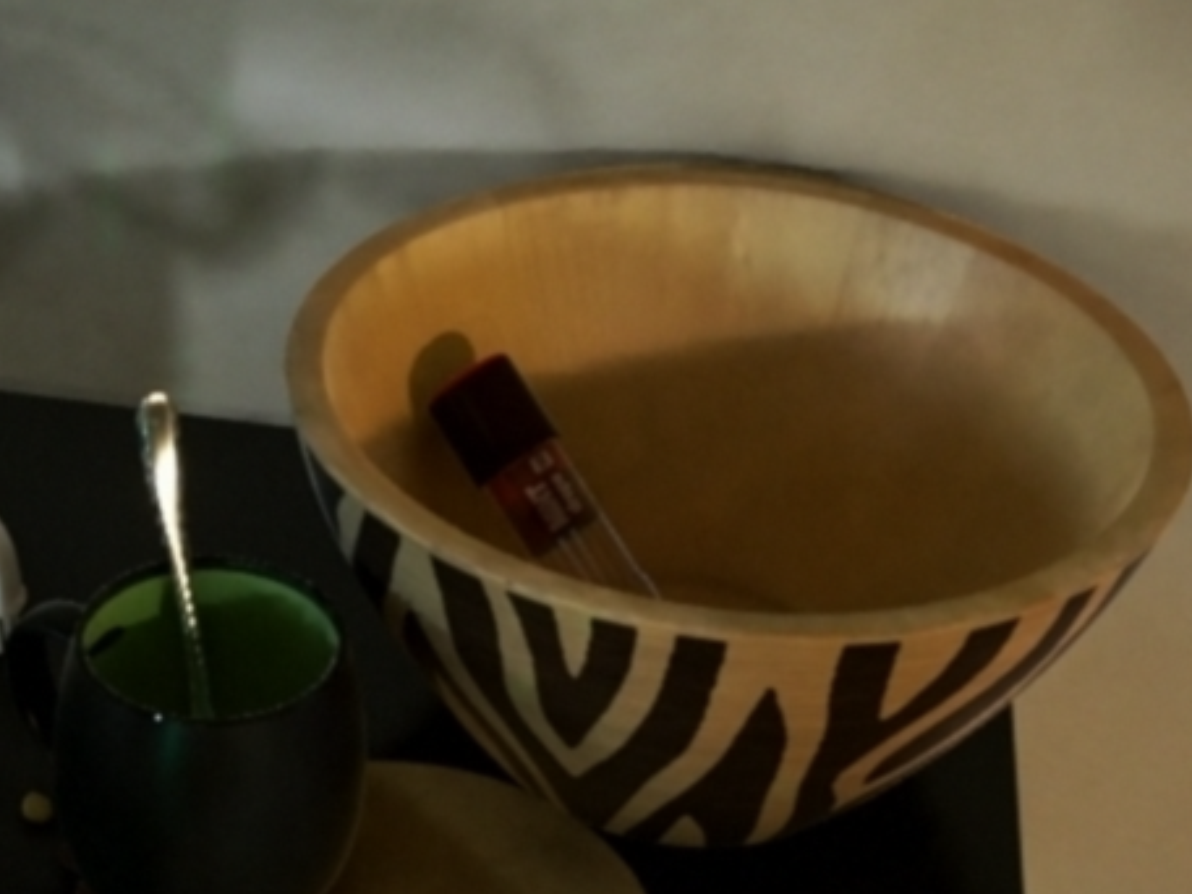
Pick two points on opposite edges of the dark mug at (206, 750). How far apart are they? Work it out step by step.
Actual span ≈ 10.6 cm
Edges: (55, 805), (360, 695)
Span in the image = √((360 − 55)² + (805 − 695)²) = 324 px
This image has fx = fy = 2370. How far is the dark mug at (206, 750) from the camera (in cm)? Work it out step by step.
Distance = focal length × actual span / span in the image = 2370 × 10.6 / 324 = 77.5 cm
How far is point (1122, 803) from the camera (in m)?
1.121
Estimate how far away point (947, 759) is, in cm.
90.7
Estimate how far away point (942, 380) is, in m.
0.918
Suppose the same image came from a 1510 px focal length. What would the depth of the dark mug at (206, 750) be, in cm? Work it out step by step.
Distance = focal length × actual span / span in the image = 1510 × 10.6 / 324 = 49.4 cm
